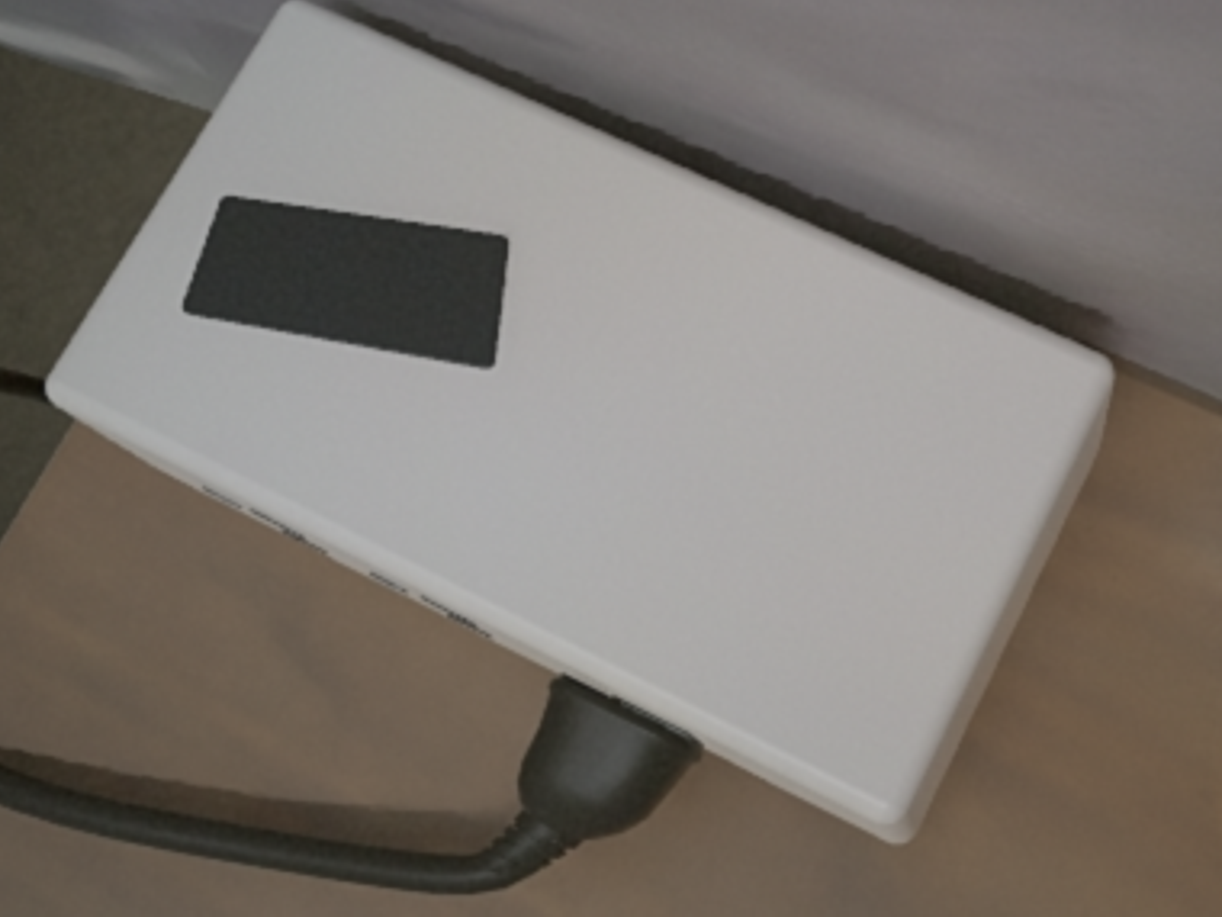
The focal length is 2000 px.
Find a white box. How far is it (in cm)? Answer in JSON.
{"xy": [869, 442], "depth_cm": 27.6}
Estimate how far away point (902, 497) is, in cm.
27.3
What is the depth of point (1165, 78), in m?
0.21
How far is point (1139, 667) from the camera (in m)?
0.31
